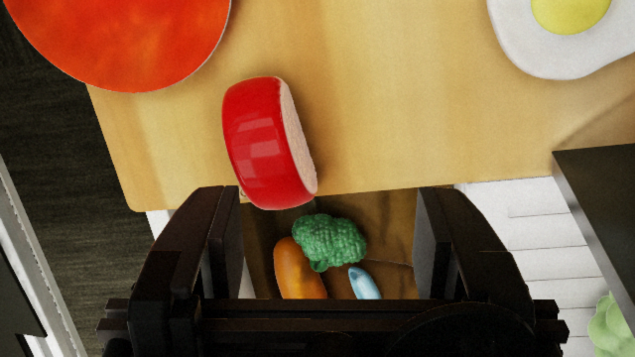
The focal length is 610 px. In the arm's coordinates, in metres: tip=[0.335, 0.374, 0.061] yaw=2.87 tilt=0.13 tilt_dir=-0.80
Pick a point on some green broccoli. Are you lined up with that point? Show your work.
Green broccoli: at (332, 235)
Spot straight below the gripper: (351, 100)
Offset right in the image ≈ -0.014 m
Offset up in the image ≈ -0.119 m
Image right, in the arm's axes = (cos(yaw), sin(yaw)) = (cos(2.87), sin(2.87)) = (-0.963, 0.268)
Image up, in the arm's axes = (-sin(yaw), cos(yaw)) = (-0.268, -0.963)
Move = offset right × image right + offset up × image up = -0.014 × (-0.963, 0.268) + (-0.119) × (-0.268, -0.963) = (0.045, 0.111) m
New position = tip + move = (0.335, 0.374) + (0.045, 0.111) = (0.380, 0.485) m
Distance to move = √(0.045² + 0.111²) = 0.120 m
Lined up (within 0.02 m)? 0.120 ≥ 0.02, so no
